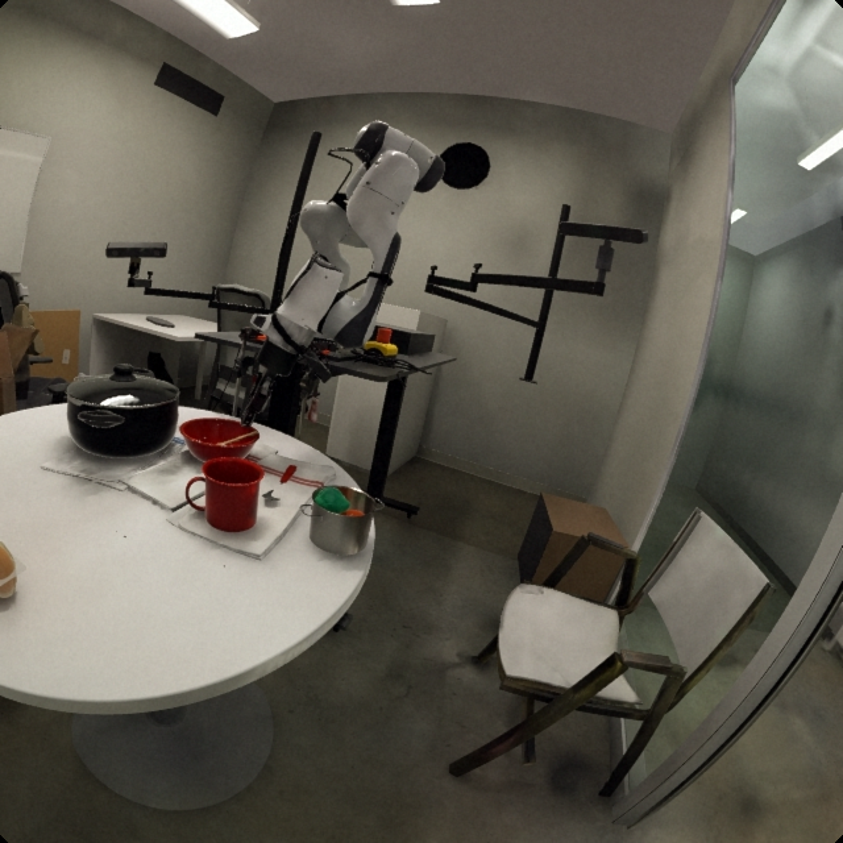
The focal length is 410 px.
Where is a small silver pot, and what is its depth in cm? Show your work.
Position in the image: (328, 532)
Endpoints: (307, 504), (368, 533)
Span in the image = sqrt((368 - 307)**2 + (533 - 504)**2) = 68 px
Actual span ~ 9.5 cm
Distance = focal length * actual span / span in the image = 410 * 9.5 / 68 = 57.3 cm
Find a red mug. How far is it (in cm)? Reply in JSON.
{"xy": [239, 494], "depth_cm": 50.0}
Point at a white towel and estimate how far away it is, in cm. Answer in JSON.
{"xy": [269, 527], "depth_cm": 54.6}
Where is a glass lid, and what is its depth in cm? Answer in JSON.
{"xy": [135, 389], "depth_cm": 61.4}
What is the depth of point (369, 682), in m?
1.051
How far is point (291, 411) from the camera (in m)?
1.062
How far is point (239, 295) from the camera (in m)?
1.772
